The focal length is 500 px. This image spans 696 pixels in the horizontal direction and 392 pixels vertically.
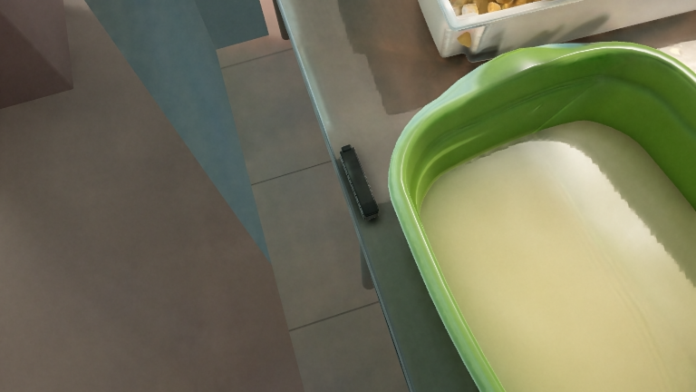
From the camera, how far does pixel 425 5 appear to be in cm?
63.0

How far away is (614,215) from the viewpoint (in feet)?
1.60

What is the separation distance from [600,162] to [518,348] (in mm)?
210

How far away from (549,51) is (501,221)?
0.17m

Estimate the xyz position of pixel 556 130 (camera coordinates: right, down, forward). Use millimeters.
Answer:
(219, -69, 522)

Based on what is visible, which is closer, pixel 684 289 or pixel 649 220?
pixel 684 289

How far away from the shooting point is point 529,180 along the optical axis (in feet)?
1.65

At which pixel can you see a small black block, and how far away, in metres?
(352, 166), 0.559 metres

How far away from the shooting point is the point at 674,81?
17.83 inches

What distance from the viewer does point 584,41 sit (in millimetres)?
633

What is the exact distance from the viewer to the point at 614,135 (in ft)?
1.71

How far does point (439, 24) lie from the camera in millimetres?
589

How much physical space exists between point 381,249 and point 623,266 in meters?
0.23

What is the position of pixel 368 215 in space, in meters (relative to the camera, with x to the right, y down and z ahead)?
(0.022, 0.021, 0.538)

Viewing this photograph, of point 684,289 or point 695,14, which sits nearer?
point 684,289

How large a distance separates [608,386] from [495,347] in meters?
0.10

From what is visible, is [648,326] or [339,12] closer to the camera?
[648,326]

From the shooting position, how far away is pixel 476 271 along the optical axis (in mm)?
475
